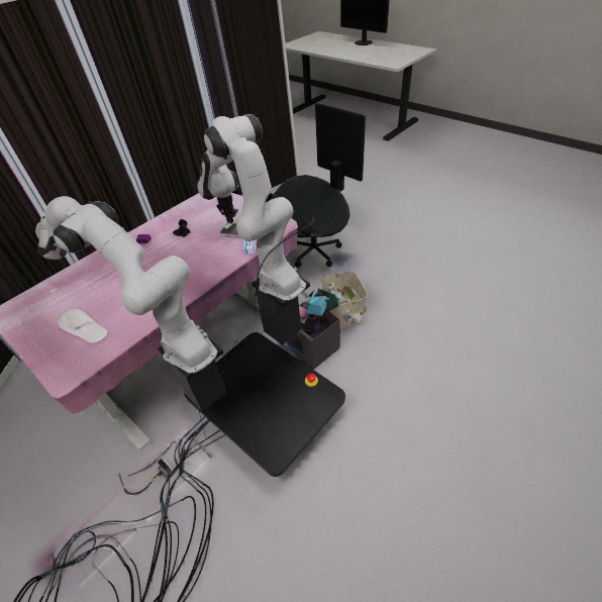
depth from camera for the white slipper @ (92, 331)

about 5.6 feet

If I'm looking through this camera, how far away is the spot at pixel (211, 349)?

about 5.2 feet

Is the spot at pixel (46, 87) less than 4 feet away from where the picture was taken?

no

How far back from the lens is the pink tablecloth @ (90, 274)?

about 6.5 feet

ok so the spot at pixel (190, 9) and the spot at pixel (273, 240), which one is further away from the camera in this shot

the spot at pixel (190, 9)

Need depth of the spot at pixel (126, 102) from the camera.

about 7.6 feet

